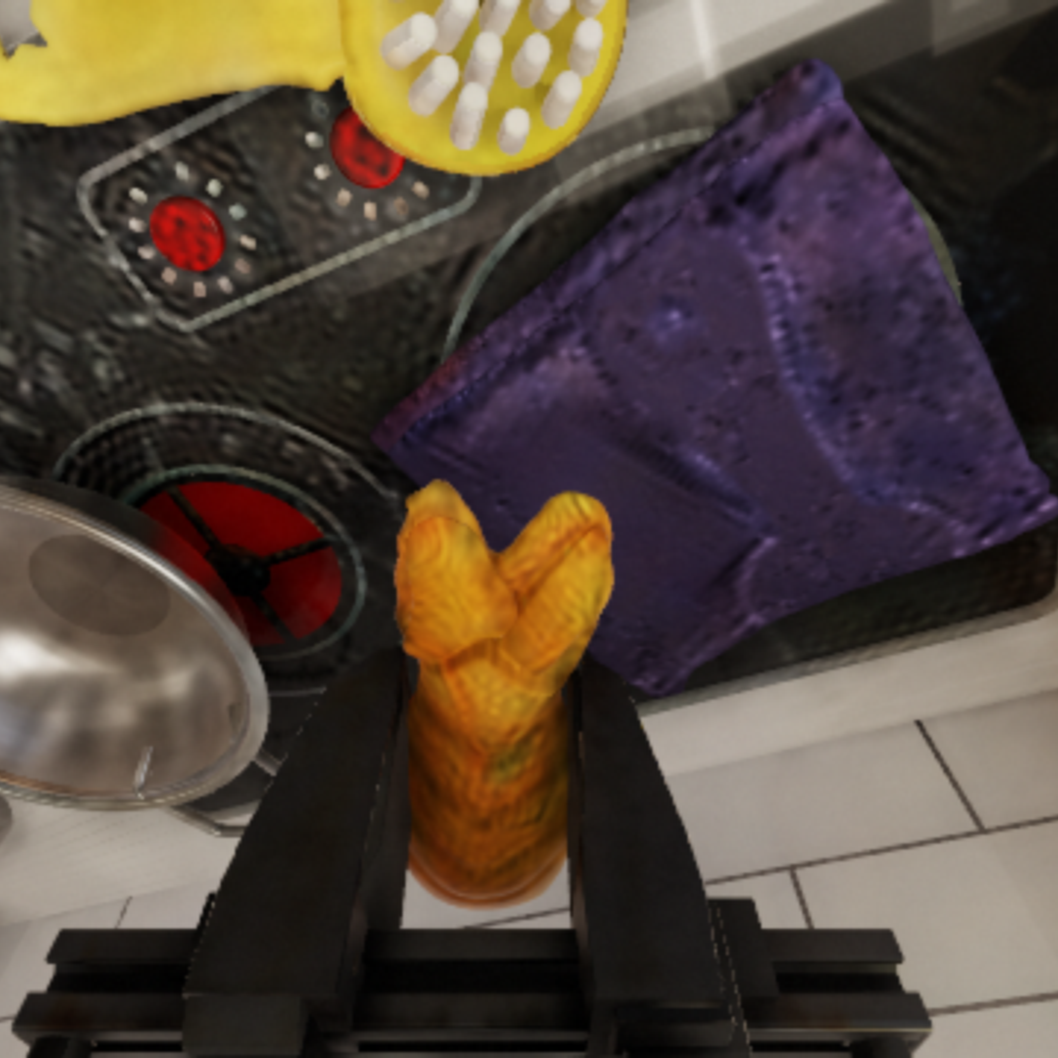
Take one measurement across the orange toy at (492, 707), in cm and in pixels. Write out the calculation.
Real span ≈ 5.7 cm
Edge pixels: (475, 910), (506, 549)
Span in pixels = √((506 − 475)² + (910 − 549)²) = 362 px
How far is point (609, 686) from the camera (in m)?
0.100
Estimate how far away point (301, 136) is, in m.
0.114
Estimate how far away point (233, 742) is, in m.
0.163
